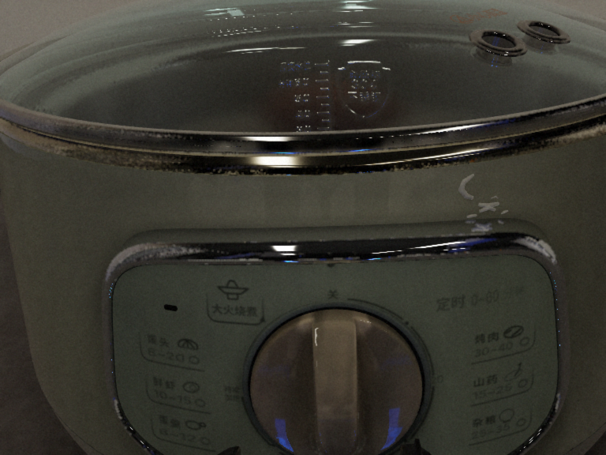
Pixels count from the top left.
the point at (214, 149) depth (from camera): 142 millimeters
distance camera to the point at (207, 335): 150 millimeters
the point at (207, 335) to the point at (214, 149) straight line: 43 millimeters
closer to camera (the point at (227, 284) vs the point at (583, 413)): the point at (227, 284)
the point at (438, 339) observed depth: 147 millimeters
